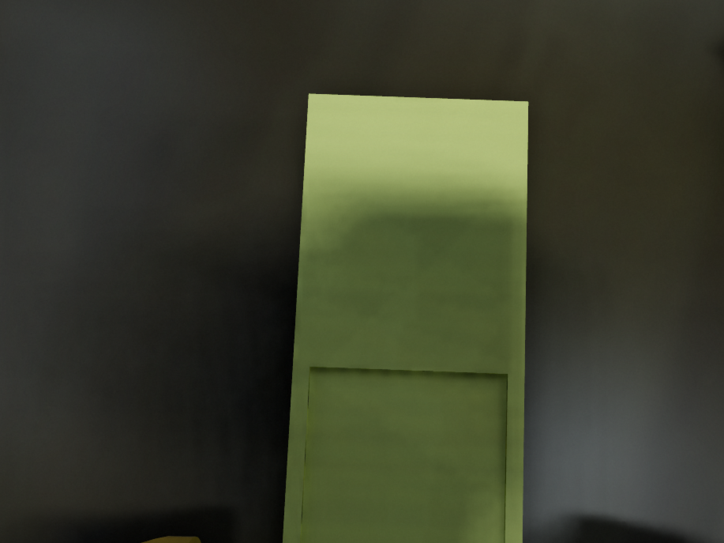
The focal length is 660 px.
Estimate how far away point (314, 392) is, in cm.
8.5
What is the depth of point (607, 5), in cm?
12.3
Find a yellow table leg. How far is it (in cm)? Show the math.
Position in the image: (392, 194)
Endpoints: (290, 410), (524, 413)
Apparent size = sqrt((524 - 290)**2 + (413 - 410)**2) = 234 px
Real size ~ 3.0 cm
Depth = focal length * real size / apparent size = 660 * 3.0 / 234 = 8.5 cm
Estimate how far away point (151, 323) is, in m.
0.115
